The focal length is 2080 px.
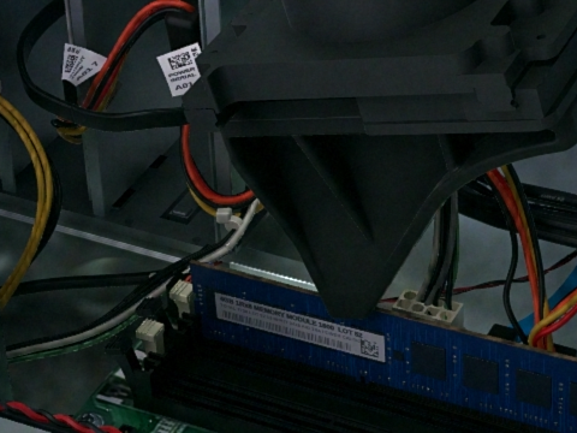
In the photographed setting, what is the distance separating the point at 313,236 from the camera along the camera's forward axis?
1.886ft

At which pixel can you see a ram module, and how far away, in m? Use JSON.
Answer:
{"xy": [394, 343], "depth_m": 0.592}

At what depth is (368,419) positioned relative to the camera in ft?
1.962

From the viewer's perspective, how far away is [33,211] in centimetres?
70.5

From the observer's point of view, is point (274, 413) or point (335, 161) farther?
point (274, 413)

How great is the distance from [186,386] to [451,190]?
4.77 inches

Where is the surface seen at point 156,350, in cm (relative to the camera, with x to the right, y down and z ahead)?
(-3.8, 3.9, 60.7)

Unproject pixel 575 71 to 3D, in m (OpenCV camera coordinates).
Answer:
(0.069, -0.035, 0.497)

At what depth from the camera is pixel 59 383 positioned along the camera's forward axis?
634mm

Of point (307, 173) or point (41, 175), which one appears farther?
point (41, 175)

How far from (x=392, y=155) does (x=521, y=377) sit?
7.8 centimetres

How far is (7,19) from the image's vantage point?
68.7 cm

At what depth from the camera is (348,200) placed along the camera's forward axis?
0.553m

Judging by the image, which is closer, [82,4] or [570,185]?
[82,4]

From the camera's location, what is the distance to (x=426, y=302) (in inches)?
23.94

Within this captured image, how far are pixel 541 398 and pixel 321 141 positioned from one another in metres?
0.100

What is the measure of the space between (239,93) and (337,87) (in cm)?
2.8

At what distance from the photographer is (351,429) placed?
59.2 centimetres
